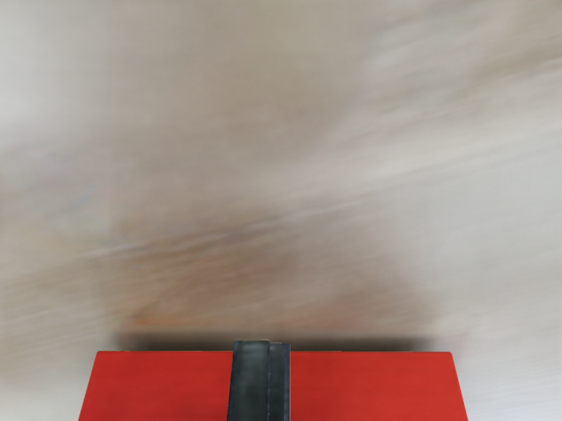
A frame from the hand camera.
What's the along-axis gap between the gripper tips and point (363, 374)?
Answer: About 0.039 m.
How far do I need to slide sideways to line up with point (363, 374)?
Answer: Right: 0.029 m.
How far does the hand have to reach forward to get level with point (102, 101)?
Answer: About 0.042 m.
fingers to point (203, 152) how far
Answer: About 0.055 m.
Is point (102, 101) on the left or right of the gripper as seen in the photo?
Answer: Left.
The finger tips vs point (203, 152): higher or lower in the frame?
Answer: Lower.
